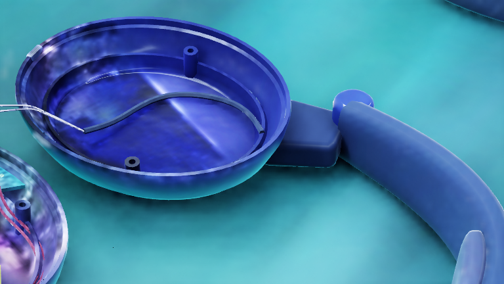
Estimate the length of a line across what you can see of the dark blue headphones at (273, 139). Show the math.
Real size ≈ 14.9 cm
Opposite edges: (19, 69), (498, 201)
Size in the image = sqrt((498 - 19)^2 + (201 - 69)^2) = 497 px
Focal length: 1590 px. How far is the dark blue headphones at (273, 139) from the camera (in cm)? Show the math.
Depth = focal length * real size / size in the image = 1590 * 14.9 / 497 = 47.7 cm
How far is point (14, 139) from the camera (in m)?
0.49
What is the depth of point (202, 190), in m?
0.45
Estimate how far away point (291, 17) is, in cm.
54.5
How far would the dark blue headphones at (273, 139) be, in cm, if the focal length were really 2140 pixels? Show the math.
Depth = focal length * real size / size in the image = 2140 * 14.9 / 497 = 64.2 cm
